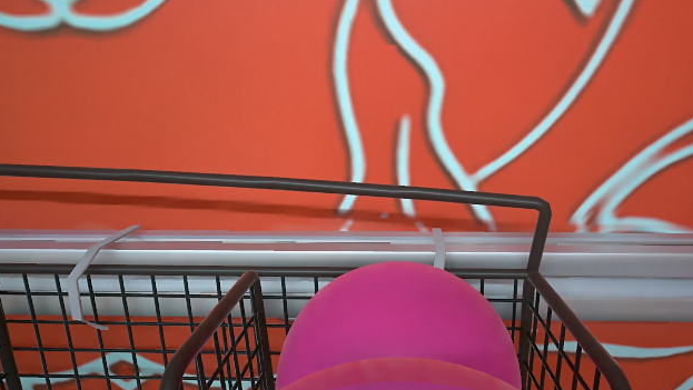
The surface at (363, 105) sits 21.8 cm from the camera.
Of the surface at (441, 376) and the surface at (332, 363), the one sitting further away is the surface at (332, 363).
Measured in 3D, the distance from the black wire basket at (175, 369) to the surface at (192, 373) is 14.4 cm.
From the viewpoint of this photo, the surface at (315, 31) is 21.5 cm away.
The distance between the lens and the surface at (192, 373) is 25.9 cm.
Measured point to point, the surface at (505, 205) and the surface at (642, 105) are 9.0 cm apart.
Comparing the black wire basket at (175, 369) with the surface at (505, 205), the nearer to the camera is the black wire basket at (175, 369).
